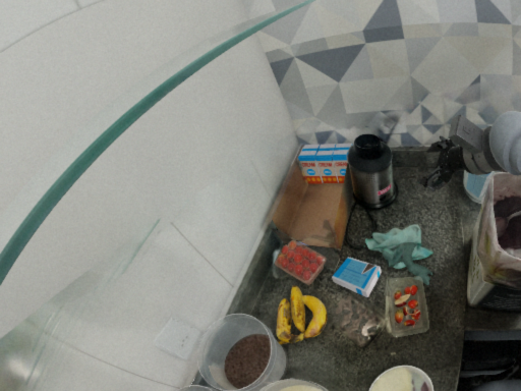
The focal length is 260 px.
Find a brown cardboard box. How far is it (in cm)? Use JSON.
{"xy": [322, 219], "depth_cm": 82.8}
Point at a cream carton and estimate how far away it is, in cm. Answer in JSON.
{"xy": [311, 169], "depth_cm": 91.5}
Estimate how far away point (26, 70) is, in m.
0.225
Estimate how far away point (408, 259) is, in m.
0.579
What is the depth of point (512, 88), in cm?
45.6
